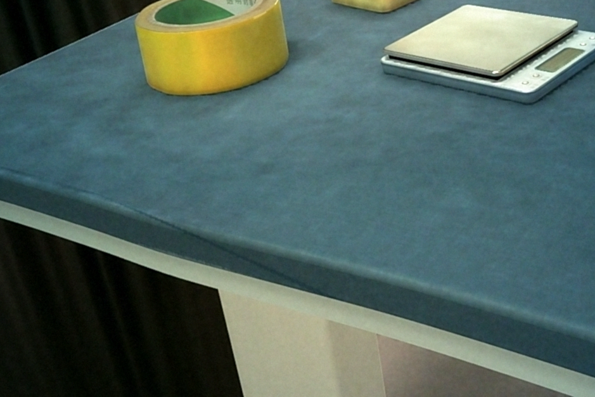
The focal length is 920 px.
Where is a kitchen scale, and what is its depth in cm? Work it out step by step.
Location: (439, 50)
Edge pixels: (399, 39), (584, 66)
Size in pixels = √((584 − 399)² + (66 − 39)²) = 187 px
Physical size ≈ 12.9 cm
Depth = focal length × physical size ÷ size in pixels = 920 × 12.9 ÷ 187 = 63.5 cm
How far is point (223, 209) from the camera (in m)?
0.486
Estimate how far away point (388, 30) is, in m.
0.707
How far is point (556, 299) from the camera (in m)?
0.384
